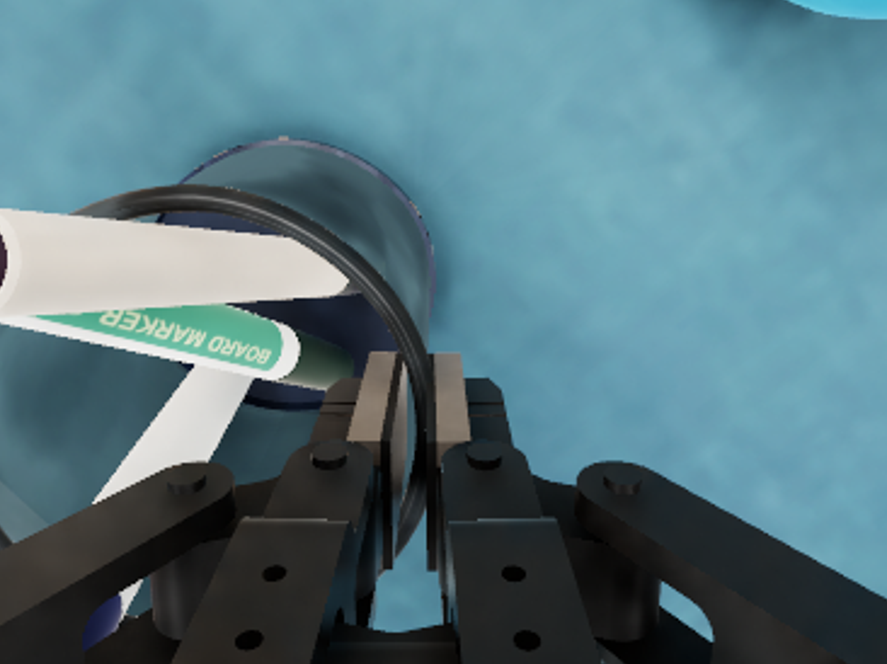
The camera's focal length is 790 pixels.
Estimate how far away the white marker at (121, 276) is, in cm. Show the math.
True span ~ 1.3 cm
Edge pixels: (121, 220), (121, 310)
Span in the image = 310 - 220 = 90 px
Depth = focal length * true span / span in the image = 790 * 1.3 / 90 = 11.4 cm
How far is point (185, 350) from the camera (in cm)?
15.5
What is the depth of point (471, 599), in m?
0.076
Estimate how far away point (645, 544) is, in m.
0.094
